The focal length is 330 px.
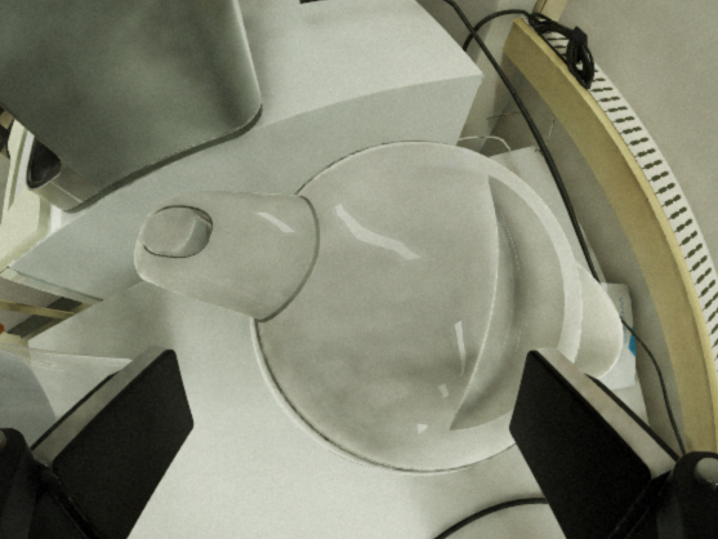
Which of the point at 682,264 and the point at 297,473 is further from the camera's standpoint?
the point at 297,473

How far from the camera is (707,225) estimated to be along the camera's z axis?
185 mm

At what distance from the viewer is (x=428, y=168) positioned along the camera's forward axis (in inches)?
3.52

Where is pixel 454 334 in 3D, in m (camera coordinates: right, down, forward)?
(0.021, 0.014, 0.069)

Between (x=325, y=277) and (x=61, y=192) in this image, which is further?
(x=61, y=192)

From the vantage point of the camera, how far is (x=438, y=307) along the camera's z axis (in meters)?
0.071

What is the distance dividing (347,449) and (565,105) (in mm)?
349

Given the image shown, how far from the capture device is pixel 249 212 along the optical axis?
0.289 ft

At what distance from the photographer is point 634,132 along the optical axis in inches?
8.49

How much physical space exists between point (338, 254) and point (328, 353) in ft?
0.080

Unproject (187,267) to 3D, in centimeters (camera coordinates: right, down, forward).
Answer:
(-5.0, -0.1, 8.7)

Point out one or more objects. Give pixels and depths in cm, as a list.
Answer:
- white electric kettle (433,348): 7.0 cm
- bundled black cord (578,50): 20.9 cm

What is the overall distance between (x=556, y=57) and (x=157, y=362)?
0.376m

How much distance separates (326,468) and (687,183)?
45.0 cm

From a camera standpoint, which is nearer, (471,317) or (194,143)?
(471,317)

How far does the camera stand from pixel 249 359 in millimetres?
299

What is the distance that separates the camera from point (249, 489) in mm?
264

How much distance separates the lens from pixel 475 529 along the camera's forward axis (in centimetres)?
25.5
